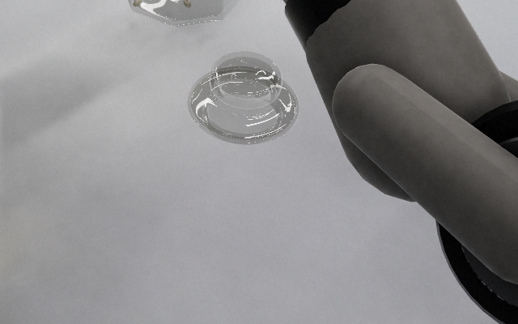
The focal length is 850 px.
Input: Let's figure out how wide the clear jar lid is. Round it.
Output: Around 0.08 m
